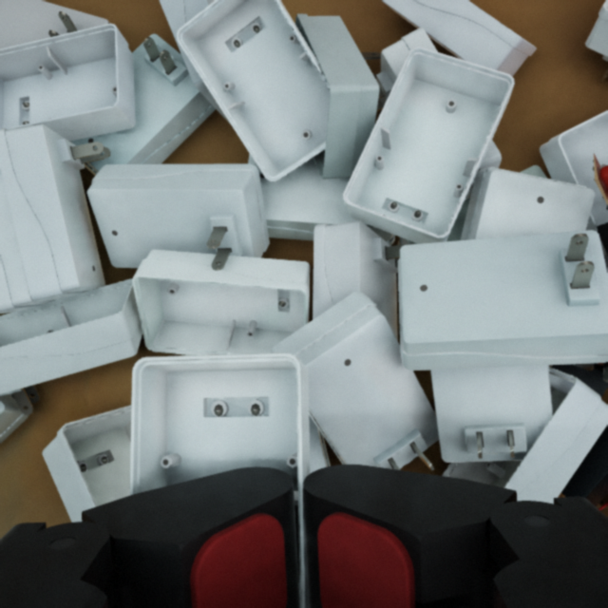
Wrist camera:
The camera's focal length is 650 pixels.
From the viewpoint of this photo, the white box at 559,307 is 255 mm away.
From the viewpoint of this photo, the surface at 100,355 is 316 mm away.
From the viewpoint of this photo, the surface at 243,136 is 327 mm away.
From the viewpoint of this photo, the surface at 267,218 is 348 mm away.
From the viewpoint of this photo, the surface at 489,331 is 257 mm away.
